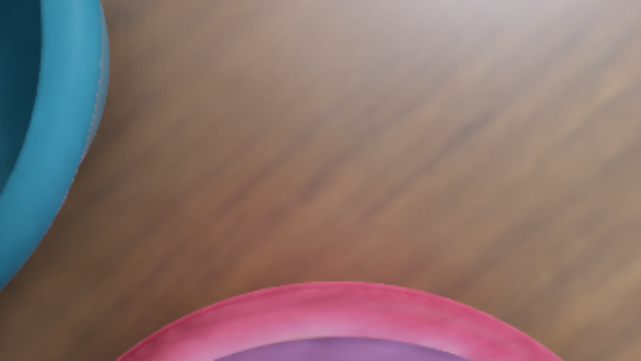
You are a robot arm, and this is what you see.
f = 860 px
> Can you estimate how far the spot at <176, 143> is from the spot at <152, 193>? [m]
0.008 meters
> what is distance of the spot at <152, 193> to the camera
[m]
0.130 meters
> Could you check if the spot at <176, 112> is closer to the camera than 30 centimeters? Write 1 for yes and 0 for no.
1
